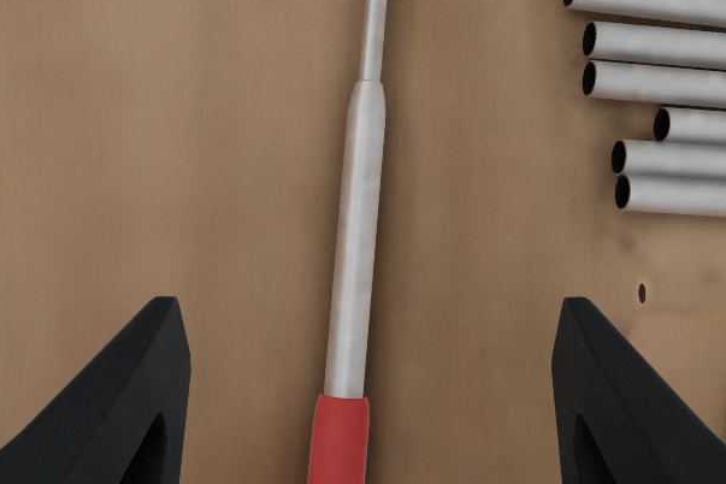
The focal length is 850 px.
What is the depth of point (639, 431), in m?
0.08
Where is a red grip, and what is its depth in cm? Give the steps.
Position in the image: (347, 455)
Edge pixels: (311, 437), (367, 442)
Span in pixels = √((367 - 311)² + (442 - 437)²) = 56 px
True span ≈ 1.3 cm
Depth = focal length × true span / span in pixels = 850 × 1.3 / 56 = 19.7 cm
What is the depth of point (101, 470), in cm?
8.4
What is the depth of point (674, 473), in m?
0.08
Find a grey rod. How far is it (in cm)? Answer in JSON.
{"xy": [344, 363], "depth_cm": 19.8}
